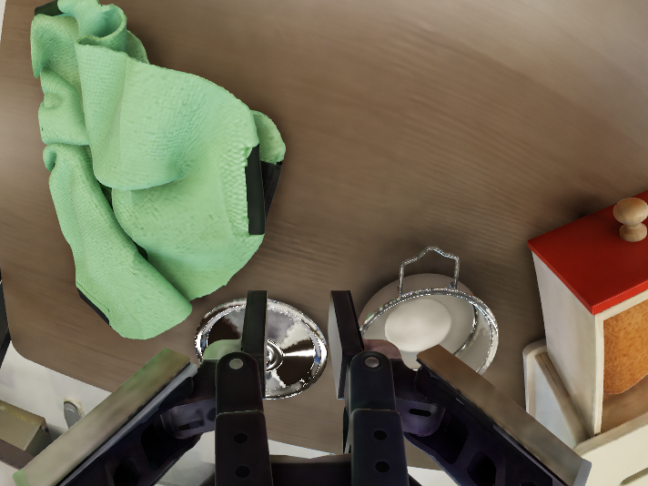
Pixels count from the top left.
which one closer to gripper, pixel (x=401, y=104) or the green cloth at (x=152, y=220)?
green cloth

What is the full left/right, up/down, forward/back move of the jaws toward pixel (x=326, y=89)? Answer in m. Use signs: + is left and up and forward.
[-0.018, 0.073, 0.098]

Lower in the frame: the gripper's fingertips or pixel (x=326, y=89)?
the gripper's fingertips

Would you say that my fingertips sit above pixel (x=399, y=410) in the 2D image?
yes

